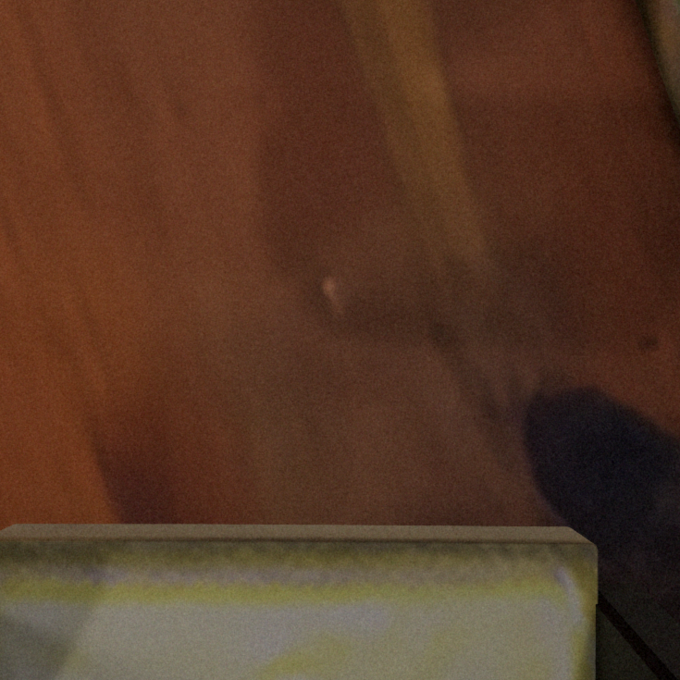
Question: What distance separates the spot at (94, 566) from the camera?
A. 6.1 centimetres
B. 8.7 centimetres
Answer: B. 8.7 centimetres

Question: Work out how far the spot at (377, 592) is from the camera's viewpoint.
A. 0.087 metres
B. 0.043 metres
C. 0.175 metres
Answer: A. 0.087 metres

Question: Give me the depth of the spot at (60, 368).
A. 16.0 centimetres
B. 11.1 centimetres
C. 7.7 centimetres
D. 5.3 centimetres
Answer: A. 16.0 centimetres

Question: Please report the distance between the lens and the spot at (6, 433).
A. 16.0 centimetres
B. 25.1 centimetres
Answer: A. 16.0 centimetres

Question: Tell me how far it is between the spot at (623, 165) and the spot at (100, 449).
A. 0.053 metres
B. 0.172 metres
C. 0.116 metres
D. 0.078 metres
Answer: C. 0.116 metres

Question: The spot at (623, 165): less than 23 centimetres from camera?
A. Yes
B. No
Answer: A. Yes

